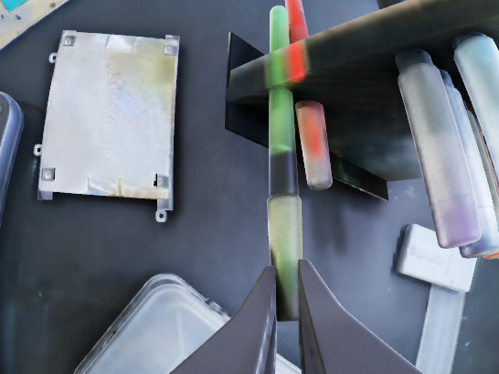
my fingertips and the silver drive cover at 90,118, less than 20 cm apart? Return JSON.
Answer: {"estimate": true}
